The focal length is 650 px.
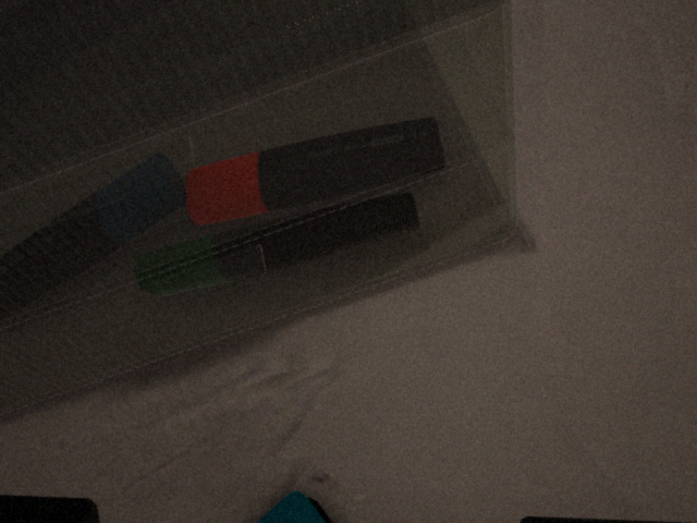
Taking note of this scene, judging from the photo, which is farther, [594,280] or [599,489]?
[594,280]

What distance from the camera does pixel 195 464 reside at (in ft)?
0.759

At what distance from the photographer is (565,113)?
27.3 cm

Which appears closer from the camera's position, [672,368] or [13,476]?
[672,368]

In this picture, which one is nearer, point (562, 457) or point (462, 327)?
point (562, 457)

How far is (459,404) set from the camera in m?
0.220

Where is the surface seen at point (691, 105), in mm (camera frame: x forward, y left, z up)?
(261, -138, 63)

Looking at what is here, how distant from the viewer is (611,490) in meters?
0.196

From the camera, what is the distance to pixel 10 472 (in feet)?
0.812

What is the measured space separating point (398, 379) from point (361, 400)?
0.049ft

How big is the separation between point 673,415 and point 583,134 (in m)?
0.119

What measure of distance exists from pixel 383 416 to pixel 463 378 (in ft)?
0.100

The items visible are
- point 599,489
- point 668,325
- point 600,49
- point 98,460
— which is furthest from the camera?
point 600,49

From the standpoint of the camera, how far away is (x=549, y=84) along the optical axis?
284 millimetres

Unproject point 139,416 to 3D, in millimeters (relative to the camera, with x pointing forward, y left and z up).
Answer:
(247, 79, -59)

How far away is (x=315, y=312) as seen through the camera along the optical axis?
0.827 feet

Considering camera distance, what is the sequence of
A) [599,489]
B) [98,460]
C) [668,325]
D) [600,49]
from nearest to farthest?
[599,489] < [668,325] < [98,460] < [600,49]

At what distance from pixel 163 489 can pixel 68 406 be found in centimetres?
5.8

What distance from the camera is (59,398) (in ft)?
0.852

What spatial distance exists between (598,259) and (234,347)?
14.0 centimetres

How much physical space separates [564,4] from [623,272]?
14.7 centimetres

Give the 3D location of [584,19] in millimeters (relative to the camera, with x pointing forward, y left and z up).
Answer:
(299, -109, 112)

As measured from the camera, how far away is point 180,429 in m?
0.240
